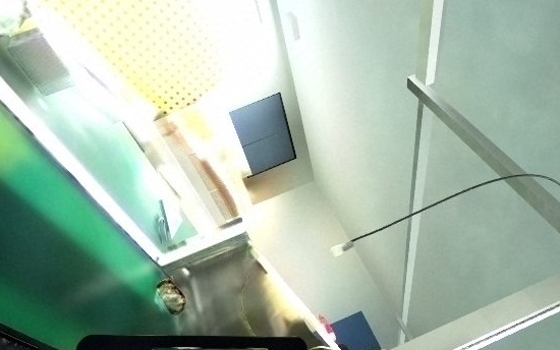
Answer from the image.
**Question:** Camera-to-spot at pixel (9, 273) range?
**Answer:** 0.435 m

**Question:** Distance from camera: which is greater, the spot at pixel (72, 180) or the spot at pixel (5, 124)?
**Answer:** the spot at pixel (72, 180)

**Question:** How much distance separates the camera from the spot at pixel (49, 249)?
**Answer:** 0.530 m

